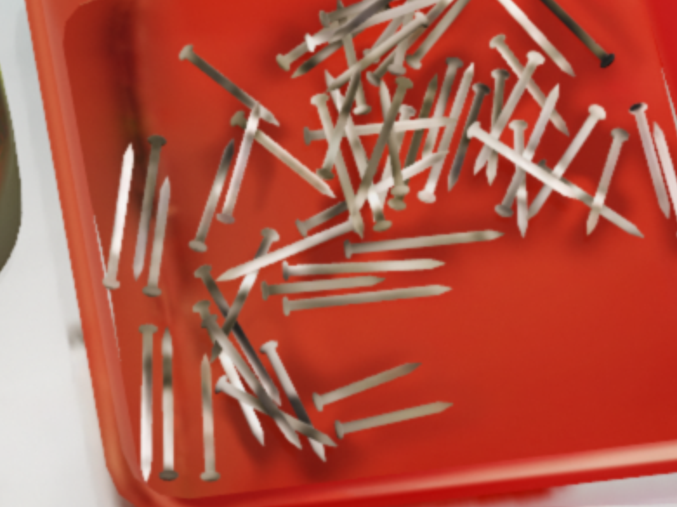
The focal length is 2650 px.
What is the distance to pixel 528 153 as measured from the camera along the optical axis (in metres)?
0.467

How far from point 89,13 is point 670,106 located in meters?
0.107

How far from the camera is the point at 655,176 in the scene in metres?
0.469

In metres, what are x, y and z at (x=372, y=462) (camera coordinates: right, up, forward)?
(0.006, -0.035, 0.447)

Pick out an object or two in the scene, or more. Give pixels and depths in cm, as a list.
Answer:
- small silver nail (429, 290): 45.8 cm

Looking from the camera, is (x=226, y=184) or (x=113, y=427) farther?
(x=226, y=184)

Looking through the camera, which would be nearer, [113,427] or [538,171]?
[113,427]

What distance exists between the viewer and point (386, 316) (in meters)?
0.458

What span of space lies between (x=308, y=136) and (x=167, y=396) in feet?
0.177

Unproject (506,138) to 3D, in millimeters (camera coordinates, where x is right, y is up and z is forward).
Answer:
(30, 21, 473)

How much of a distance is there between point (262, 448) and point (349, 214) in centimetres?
4.6

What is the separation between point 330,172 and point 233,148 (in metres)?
0.020

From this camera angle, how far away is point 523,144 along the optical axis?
471mm

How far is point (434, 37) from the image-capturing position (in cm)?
47.9

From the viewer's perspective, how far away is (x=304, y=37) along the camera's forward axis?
1.554ft

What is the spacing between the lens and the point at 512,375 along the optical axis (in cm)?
45.4

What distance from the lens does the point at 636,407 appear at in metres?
0.453
